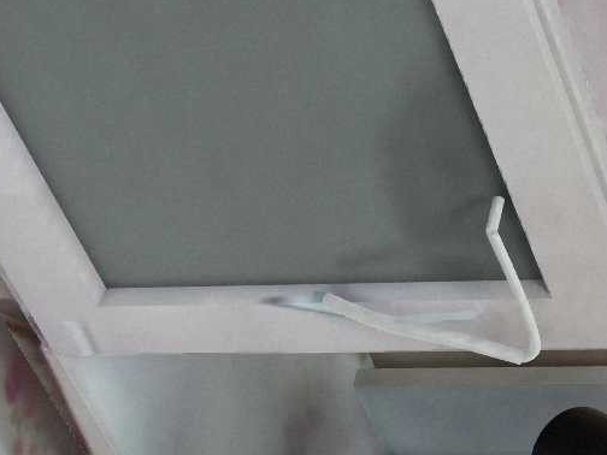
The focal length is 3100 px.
**Judging from the image, how far is pixel [72, 64] from pixel [320, 294]?
Options: 0.7 feet | 0.4 feet**
0.7 feet

**Depth to pixel [320, 294], please.
Options: 2.7 feet | 5.7 feet**
5.7 feet

**I need the actual distance from pixel [242, 69] to pixel [482, 377], not the on-screen one.
Options: 2.3 feet | 1.1 feet**
2.3 feet

